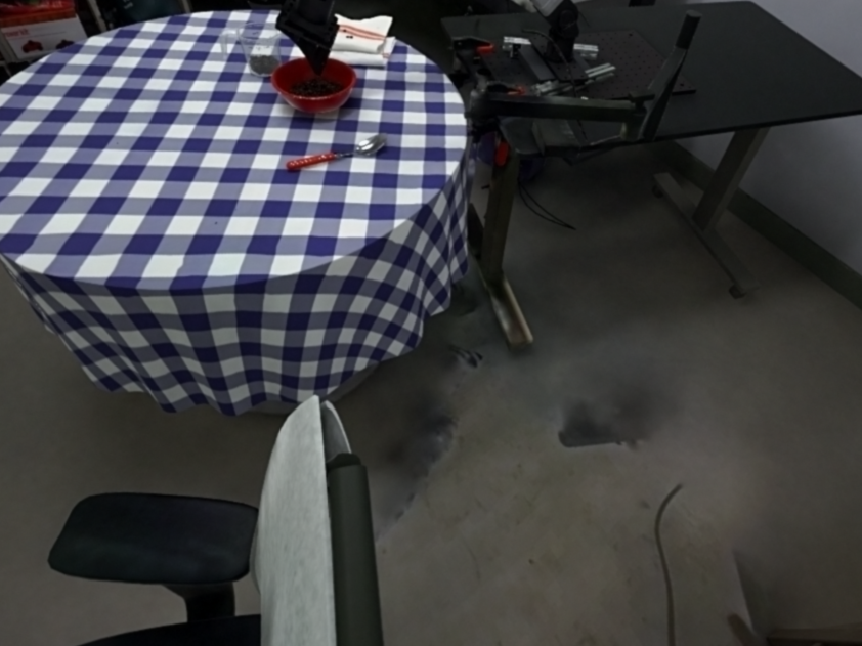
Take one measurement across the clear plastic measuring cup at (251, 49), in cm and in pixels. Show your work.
Actual size ≈ 10.3 cm
Edge pixels: (251, 22), (251, 72)
Apparent size = 72 − 22 = 50 px
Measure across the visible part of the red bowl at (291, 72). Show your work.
Actual size ≈ 15.0 cm
Edge pixels: (272, 84), (352, 87)
Apparent size = √((352 − 272)² + (87 − 84)²) = 80 px
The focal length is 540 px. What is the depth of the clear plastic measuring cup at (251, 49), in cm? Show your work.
Distance from the camera = focal length × actual size ÷ apparent size = 540 × 10.3 ÷ 50 = 111.2 cm
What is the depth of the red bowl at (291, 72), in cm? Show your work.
Distance from the camera = focal length × actual size ÷ apparent size = 540 × 15.0 ÷ 80 = 101.2 cm
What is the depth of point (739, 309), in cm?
183.2
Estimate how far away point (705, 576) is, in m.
1.275
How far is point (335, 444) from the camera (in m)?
0.308
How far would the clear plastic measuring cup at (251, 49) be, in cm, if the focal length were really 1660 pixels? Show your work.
Distance from the camera = focal length × actual size ÷ apparent size = 1660 × 10.3 ÷ 50 = 342.0 cm
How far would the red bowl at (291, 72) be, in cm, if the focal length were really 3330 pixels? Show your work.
Distance from the camera = focal length × actual size ÷ apparent size = 3330 × 15.0 ÷ 80 = 624.4 cm
